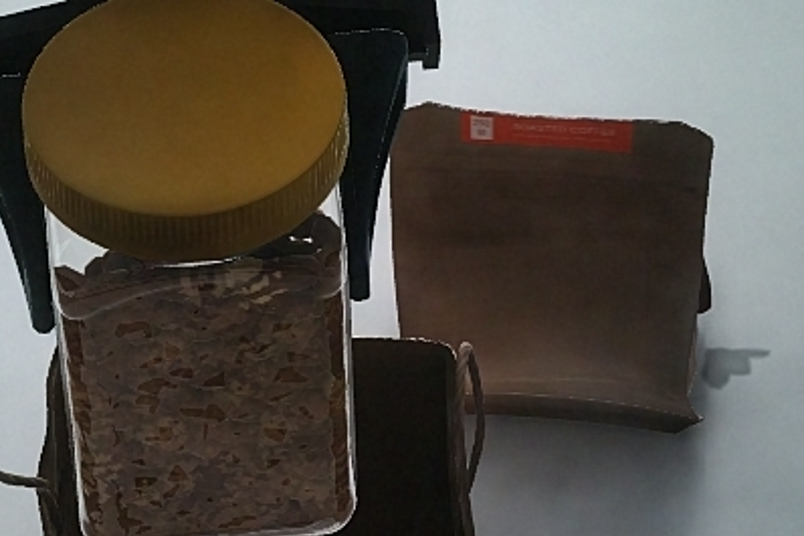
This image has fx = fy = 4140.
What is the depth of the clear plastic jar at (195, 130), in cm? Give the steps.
Actual span ≈ 9.1 cm
Opposite edges: (22, 130), (349, 130)
Span in pixels = 349 - 22 = 327 px
Depth = focal length * actual span / span in pixels = 4140 * 9.1 / 327 = 115.2 cm
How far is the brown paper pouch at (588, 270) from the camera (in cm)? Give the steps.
Actual span ≈ 11.9 cm
Opposite edges: (392, 255), (708, 280)
Span in pixels = sqrt((708 - 392)^2 + (280 - 255)^2) = 317 px
Depth = focal length * actual span / span in pixels = 4140 * 11.9 / 317 = 155.4 cm
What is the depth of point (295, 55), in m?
1.173
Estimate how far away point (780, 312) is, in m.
1.680
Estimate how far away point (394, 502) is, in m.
1.403
